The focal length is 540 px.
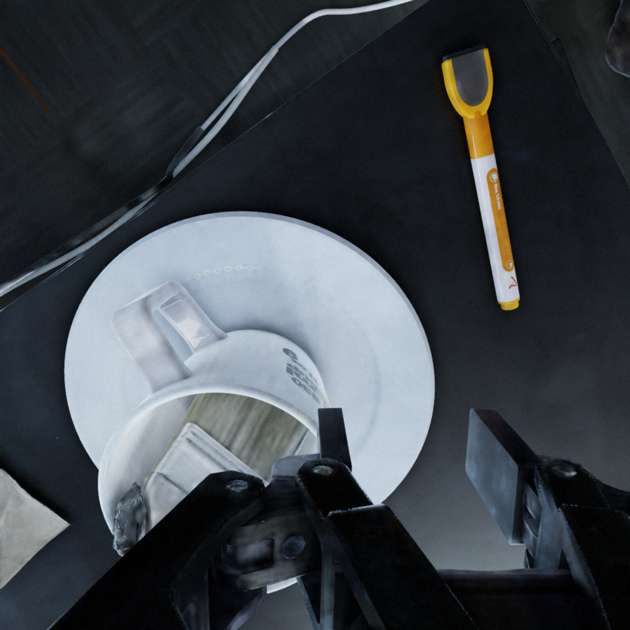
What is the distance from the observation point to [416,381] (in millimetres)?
275

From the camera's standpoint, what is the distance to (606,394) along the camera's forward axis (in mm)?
289

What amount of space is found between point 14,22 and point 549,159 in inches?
37.11

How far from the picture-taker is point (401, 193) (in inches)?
10.14

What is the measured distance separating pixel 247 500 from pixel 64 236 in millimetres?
990

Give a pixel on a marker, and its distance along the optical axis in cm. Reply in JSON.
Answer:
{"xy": [480, 165], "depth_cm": 24.3}

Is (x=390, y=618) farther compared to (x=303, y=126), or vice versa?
(x=303, y=126)

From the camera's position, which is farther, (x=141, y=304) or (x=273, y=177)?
(x=273, y=177)

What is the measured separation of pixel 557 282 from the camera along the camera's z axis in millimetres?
270

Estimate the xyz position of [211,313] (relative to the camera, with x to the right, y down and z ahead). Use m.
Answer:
(-0.052, -0.001, 0.274)

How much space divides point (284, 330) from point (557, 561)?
192 millimetres

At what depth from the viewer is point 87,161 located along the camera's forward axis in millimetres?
936

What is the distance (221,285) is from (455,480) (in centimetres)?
17.1

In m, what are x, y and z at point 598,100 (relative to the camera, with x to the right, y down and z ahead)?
(0.464, -0.352, 0.889)

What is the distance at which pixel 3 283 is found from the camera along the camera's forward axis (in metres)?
0.994

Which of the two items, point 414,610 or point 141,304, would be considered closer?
point 414,610

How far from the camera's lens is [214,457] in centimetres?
23.2

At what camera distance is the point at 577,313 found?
275 millimetres
